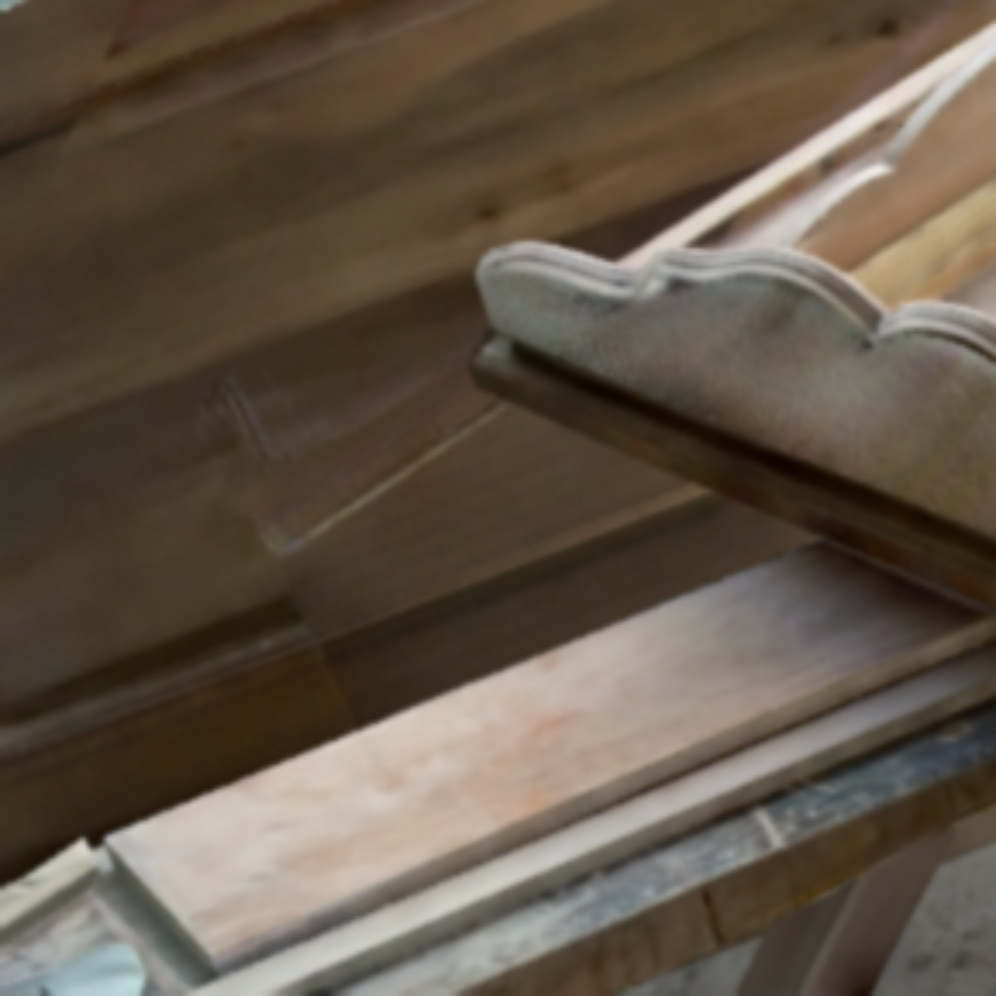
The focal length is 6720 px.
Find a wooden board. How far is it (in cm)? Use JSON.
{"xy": [429, 766], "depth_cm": 370.6}
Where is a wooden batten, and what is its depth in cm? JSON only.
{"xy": [952, 690], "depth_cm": 366.3}
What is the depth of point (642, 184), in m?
4.453
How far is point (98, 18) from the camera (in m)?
4.374
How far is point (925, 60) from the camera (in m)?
4.484
